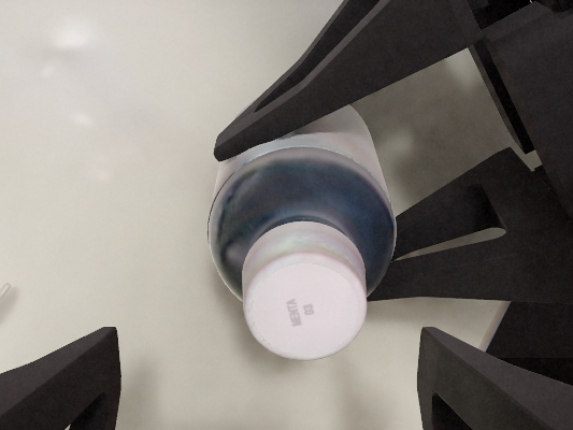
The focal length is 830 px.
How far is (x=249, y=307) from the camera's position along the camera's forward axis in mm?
179

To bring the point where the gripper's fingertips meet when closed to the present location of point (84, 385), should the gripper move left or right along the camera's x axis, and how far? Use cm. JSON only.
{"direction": "left", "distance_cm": 3.0}

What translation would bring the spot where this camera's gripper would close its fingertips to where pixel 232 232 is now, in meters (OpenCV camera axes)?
(-0.010, -0.024, 0.035)

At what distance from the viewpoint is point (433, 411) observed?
0.507 feet

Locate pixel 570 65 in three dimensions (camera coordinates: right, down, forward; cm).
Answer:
(6.3, -3.3, 18.4)

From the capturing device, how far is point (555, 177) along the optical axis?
20.1cm

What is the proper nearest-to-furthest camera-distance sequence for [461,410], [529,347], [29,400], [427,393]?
1. [29,400]
2. [461,410]
3. [427,393]
4. [529,347]

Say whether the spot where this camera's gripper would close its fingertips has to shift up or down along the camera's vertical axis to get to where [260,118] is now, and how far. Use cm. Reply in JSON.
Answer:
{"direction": "up", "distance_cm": 5.3}

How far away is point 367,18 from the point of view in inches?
7.53

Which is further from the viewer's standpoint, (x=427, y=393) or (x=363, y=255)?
(x=363, y=255)

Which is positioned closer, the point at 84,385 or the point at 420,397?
the point at 84,385

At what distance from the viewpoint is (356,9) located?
0.23 m

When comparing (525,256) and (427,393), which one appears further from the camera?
(525,256)

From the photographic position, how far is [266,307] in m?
0.18

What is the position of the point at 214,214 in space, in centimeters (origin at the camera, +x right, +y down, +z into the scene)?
(-1.8, 0.0, 20.8)

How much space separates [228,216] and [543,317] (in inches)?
35.35

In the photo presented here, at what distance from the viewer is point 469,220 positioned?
9.96 inches

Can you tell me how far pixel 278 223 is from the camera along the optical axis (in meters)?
0.20

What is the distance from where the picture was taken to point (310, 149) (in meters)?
0.20

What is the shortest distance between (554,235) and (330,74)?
0.07 m

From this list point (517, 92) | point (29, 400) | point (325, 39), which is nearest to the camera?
point (29, 400)

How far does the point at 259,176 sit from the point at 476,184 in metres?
0.08

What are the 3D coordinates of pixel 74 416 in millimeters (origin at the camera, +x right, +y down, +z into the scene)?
(-34, 32, 132)

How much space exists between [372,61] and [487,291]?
0.225ft

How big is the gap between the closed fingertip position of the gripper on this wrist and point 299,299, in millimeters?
16

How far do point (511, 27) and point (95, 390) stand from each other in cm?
12.0

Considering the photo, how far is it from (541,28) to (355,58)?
0.135 feet
